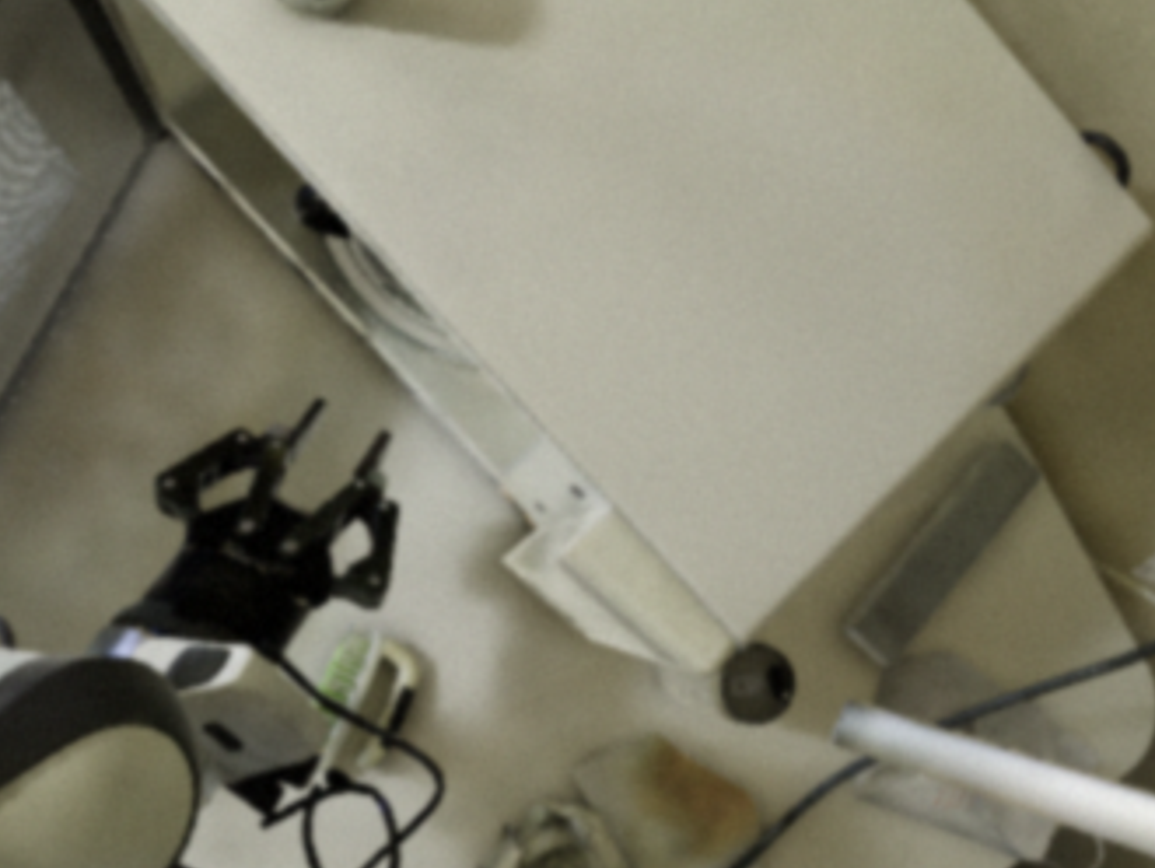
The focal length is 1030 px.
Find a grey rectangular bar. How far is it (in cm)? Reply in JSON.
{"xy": [1002, 495], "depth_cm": 87.7}
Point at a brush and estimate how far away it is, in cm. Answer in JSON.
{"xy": [365, 645], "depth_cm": 75.1}
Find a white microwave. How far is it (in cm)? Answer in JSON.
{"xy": [820, 131], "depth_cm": 56.0}
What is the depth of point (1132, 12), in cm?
61.8
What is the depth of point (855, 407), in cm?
54.8
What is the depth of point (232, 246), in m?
0.786
